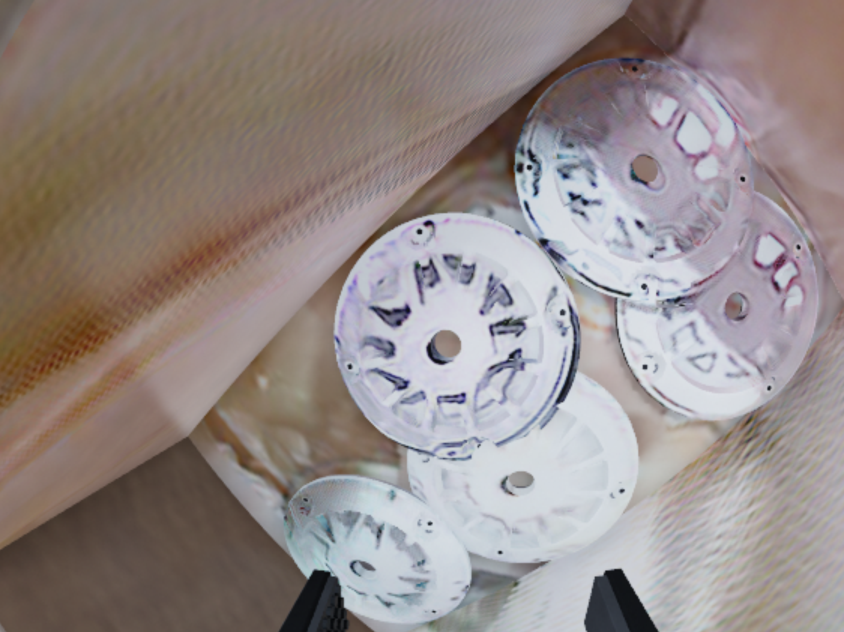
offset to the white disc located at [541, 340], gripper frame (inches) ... right 1.5; up 1.7; forward 4.9
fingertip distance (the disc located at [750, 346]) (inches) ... 7.9
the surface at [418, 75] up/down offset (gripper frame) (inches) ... up 5.6
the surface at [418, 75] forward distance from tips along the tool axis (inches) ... 1.3
